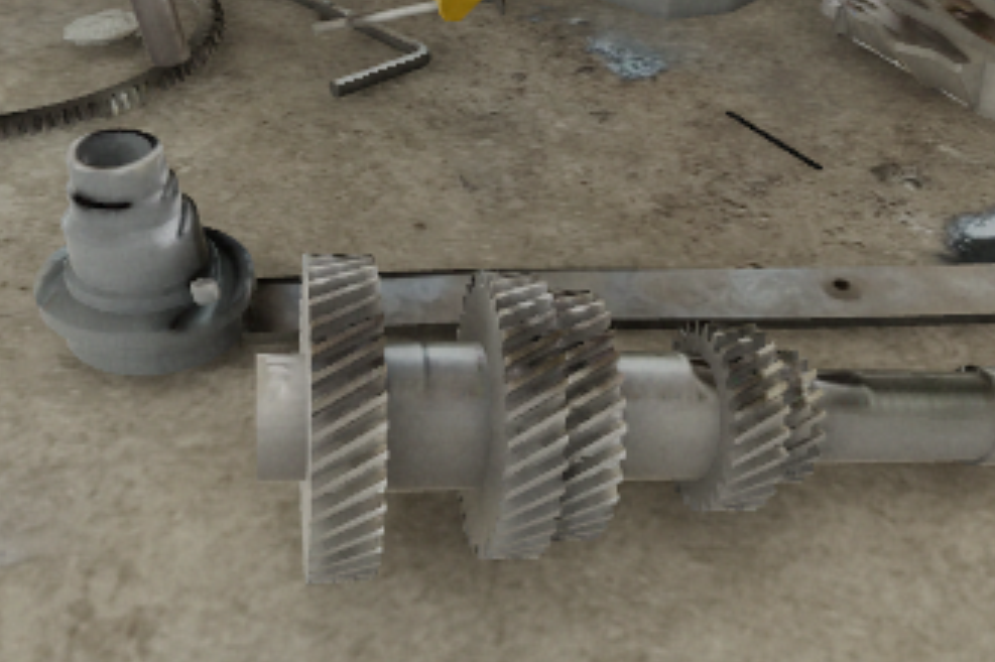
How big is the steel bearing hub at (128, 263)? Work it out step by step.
Real span ≈ 13.0 cm
Opposite edges: (66, 186), (208, 362)
Span in the image = √((208 - 66)² + (362 - 186)²) = 226 px
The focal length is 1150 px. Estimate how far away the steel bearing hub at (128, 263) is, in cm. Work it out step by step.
Distance from the camera = focal length · real span / span in the image = 1150 · 13.0 / 226 = 66.2 cm
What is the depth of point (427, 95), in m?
1.040
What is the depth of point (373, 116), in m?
1.003
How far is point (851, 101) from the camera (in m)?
1.088
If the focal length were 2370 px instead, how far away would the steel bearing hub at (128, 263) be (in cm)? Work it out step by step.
Distance from the camera = focal length · real span / span in the image = 2370 · 13.0 / 226 = 136.3 cm
